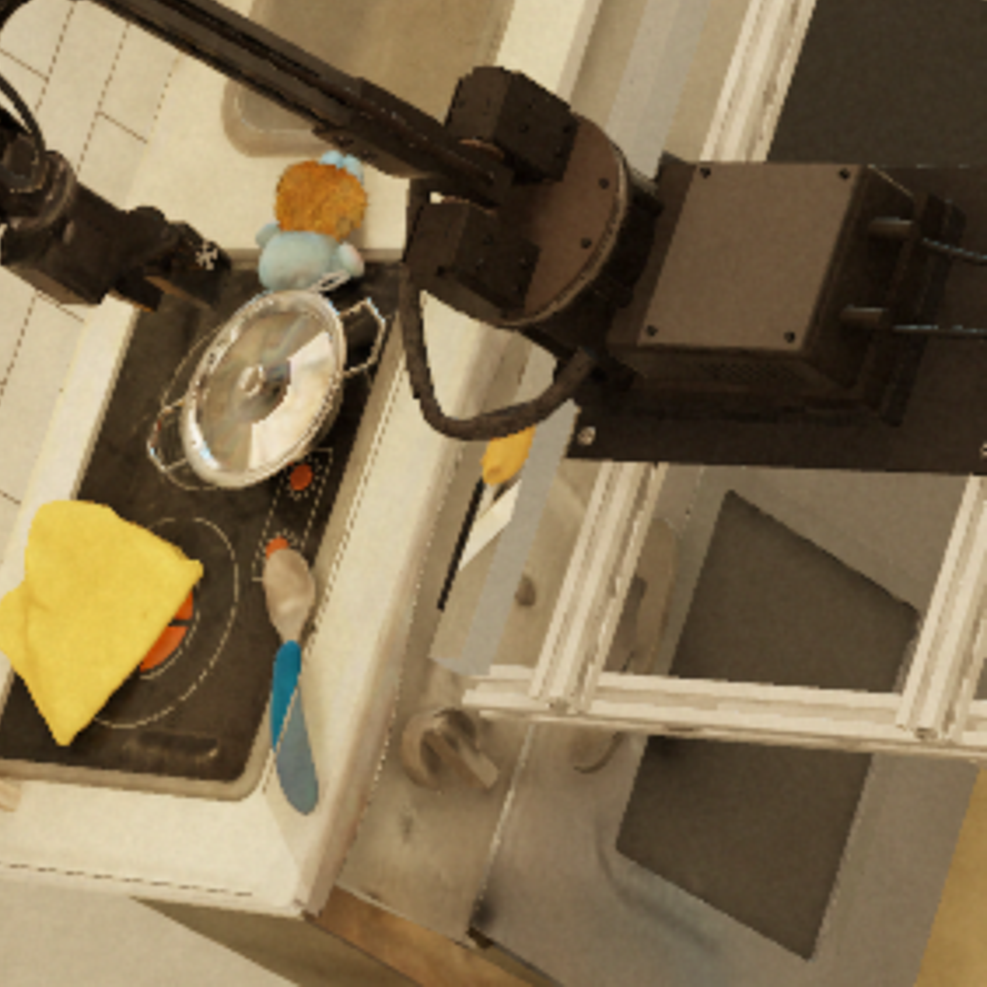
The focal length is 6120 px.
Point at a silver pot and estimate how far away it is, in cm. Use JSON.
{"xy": [190, 428], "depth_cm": 290.9}
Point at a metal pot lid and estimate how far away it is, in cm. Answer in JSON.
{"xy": [271, 390], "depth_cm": 287.9}
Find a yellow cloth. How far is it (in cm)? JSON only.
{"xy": [85, 642], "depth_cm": 292.5}
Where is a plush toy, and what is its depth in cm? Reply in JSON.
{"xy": [313, 236], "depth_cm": 292.2}
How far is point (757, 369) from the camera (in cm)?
255.6
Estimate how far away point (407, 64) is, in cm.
307.1
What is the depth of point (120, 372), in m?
3.015
